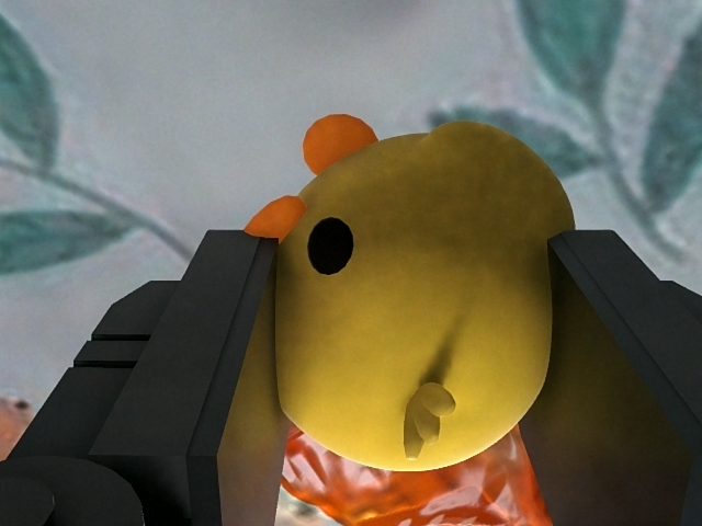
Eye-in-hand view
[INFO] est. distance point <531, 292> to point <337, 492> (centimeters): 10.5
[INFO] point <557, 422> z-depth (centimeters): 6.5
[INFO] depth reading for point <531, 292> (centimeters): 6.5
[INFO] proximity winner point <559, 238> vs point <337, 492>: point <559, 238>
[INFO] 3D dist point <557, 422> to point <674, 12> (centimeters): 8.8
